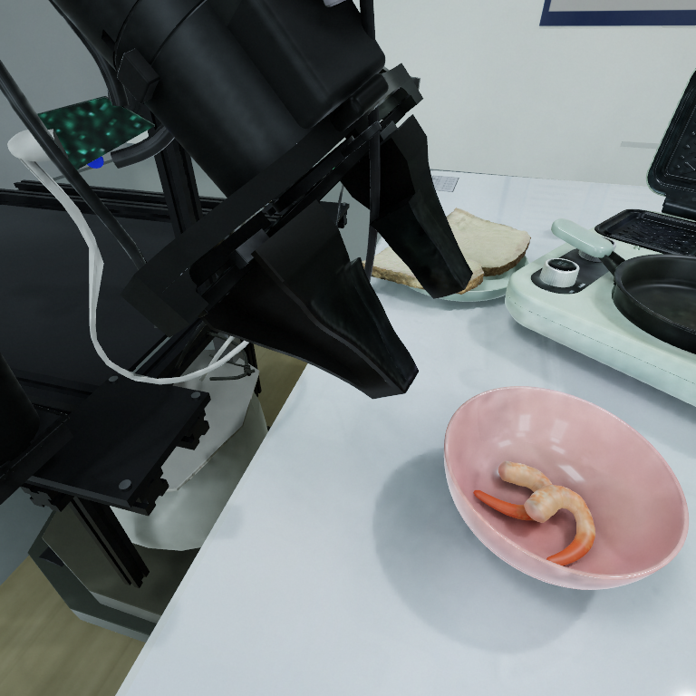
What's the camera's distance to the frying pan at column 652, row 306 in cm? 40.3 cm
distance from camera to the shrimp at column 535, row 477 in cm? 28.3 cm
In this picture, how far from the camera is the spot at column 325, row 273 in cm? 12.2 cm
